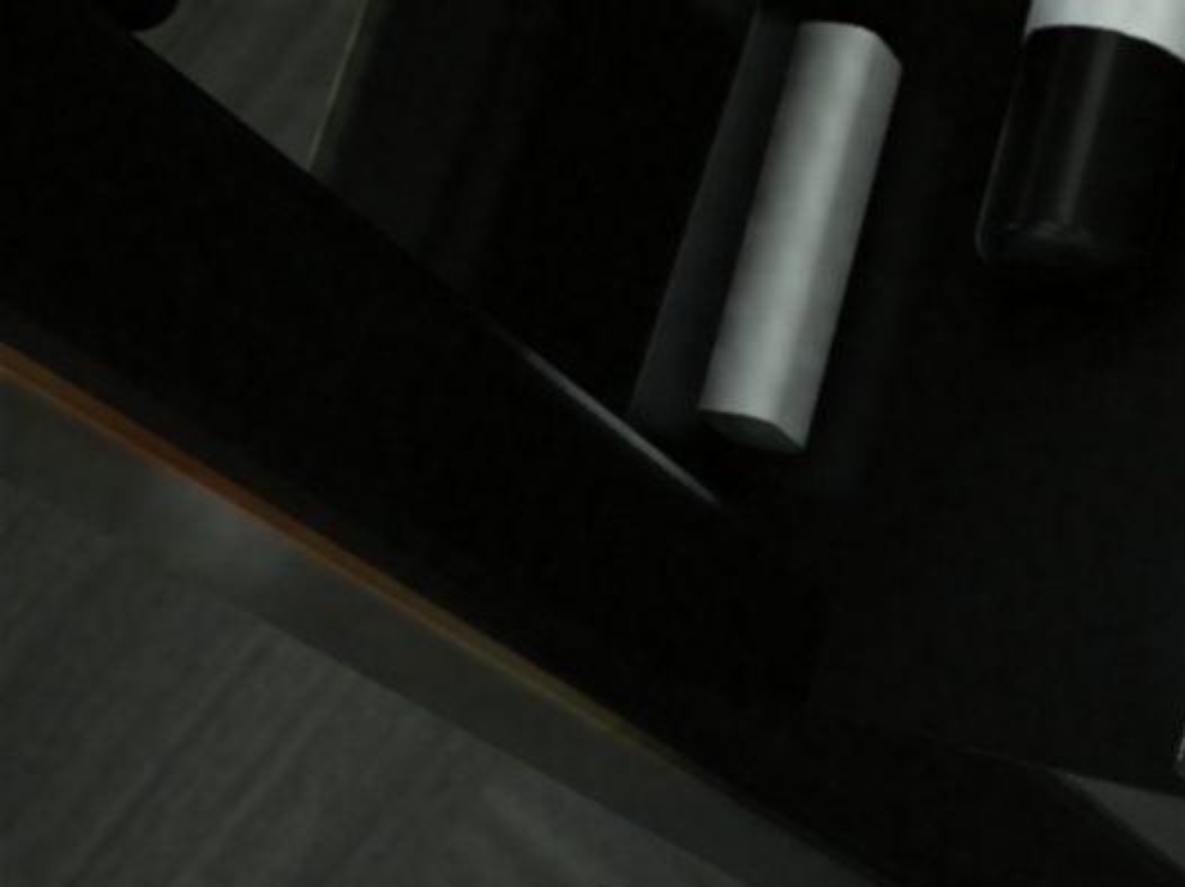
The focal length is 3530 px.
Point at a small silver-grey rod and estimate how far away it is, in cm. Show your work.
Location: (836, 127)
Edges: (746, 445), (857, 27)
Size in the image = sqrt((857 - 746)^2 + (445 - 27)^2) = 432 px
Physical size ≈ 4.4 cm
Distance = focal length * physical size / size in the image = 3530 * 4.4 / 432 = 36.0 cm
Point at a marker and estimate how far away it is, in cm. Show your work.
Location: (1100, 167)
Edges: (1007, 116), (1175, 158)
Size in the image = sqrt((1175 - 1007)^2 + (158 - 116)^2) = 173 px
Physical size ≈ 1.7 cm
Distance = focal length * physical size / size in the image = 3530 * 1.7 / 173 = 34.7 cm
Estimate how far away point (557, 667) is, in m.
0.309
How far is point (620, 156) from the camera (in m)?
0.319
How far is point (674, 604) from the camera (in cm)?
32.3
